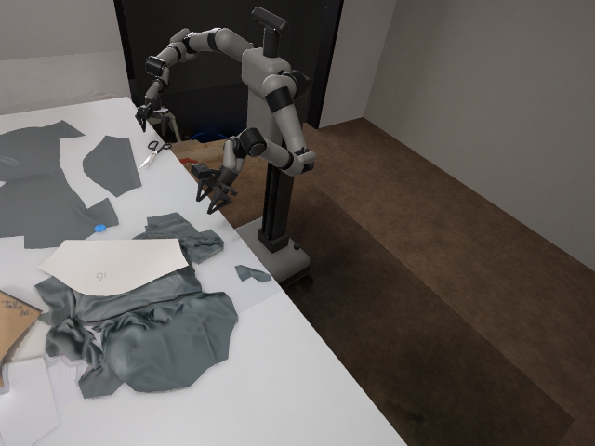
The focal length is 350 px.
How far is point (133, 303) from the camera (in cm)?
93.9
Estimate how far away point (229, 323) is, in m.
0.974
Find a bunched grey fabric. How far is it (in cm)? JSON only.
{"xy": [165, 342], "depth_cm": 87.5}
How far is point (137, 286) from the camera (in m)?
0.968
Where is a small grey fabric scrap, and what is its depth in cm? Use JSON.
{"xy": [242, 274], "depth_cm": 110.8}
